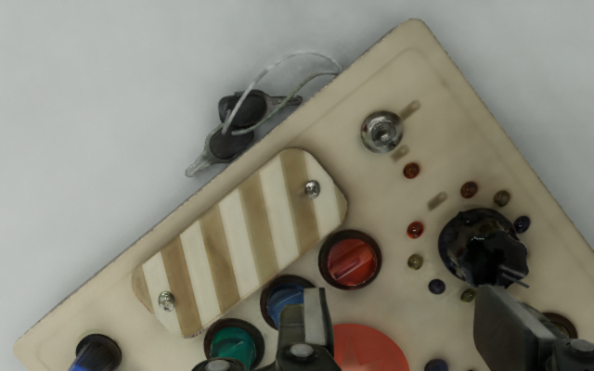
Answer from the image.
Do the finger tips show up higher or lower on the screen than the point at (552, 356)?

Higher.

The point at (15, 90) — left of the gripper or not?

Yes.

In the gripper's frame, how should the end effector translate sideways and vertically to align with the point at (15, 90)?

14.6 cm left / 6.9 cm up.

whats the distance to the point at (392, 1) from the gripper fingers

Roughly 11.7 cm.

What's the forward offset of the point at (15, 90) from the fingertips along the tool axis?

Roughly 5.8 cm.

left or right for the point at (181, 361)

Left.

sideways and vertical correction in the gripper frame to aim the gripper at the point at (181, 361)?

7.7 cm left / 3.3 cm down.

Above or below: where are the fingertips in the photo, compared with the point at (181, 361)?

Above.

